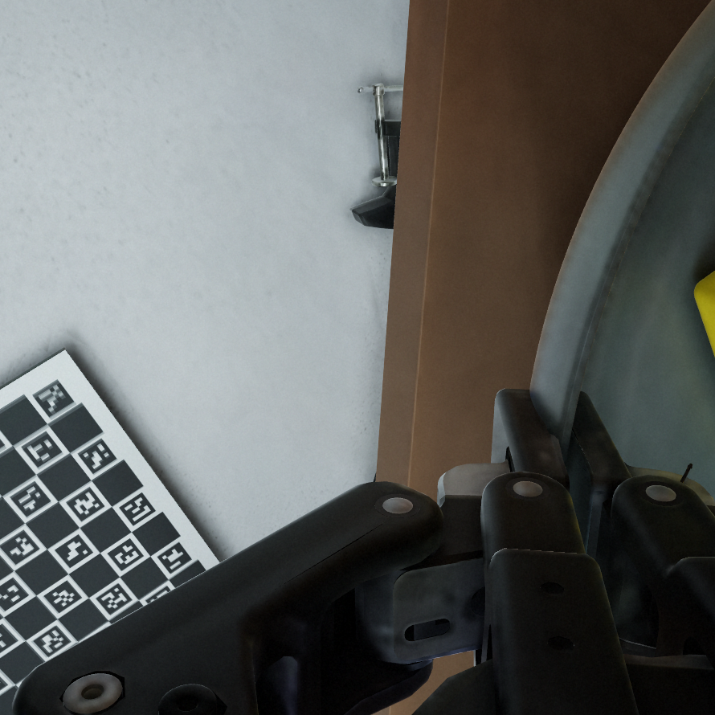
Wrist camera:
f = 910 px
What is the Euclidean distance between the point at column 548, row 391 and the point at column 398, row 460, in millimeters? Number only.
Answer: 103
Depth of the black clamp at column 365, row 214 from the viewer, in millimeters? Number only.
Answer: 769
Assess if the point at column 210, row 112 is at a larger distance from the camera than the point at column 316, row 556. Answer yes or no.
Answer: yes
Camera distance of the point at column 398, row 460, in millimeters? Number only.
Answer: 249
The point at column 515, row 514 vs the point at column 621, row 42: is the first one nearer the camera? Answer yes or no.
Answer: yes
